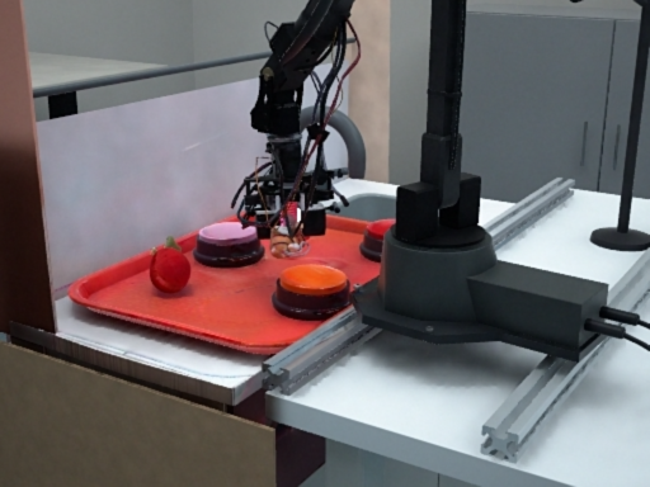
Give the 3D distance separating the red plush fruit located at (178, 268) and the point at (253, 218). Roughly is fine. Spell it out.
twenty-nine centimetres

Can you tell how far the point at (588, 302) is from the camera? Roughly is fine. Spell it out.
seventy-seven centimetres

Estimate the real-world distance between the orange button located at (296, 284) and the pink button located at (213, 246). Roughly is fine. Spell it out.
eighteen centimetres

Of the point at (556, 469) and the red plush fruit located at (178, 268), which lies nearer to the camera?
the point at (556, 469)

What depth does the camera see the orange button located at (296, 284) at? Roughly is fine. Spell it out.
ninety-five centimetres

How far does the camera sit from the pink button located at (213, 246)? Roughly is fine. Spell it out.
one hundred ten centimetres

